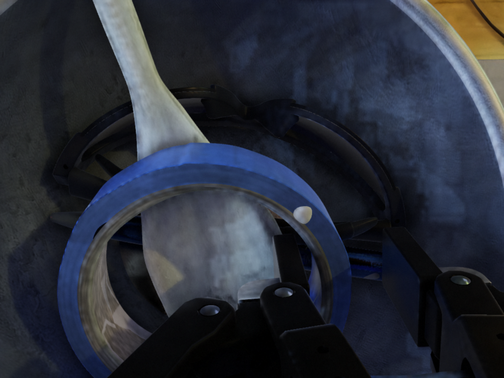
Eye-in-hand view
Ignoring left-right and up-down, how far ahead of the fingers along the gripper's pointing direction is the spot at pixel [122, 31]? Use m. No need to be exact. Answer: 0.01 meters.
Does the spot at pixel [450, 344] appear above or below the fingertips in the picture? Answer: Below.
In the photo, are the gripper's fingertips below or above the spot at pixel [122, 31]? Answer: Below.
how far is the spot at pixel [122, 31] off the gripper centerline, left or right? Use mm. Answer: Left by 69 millimeters.
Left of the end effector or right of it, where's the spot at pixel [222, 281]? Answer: Left.
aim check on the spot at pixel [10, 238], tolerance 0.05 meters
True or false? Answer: False.
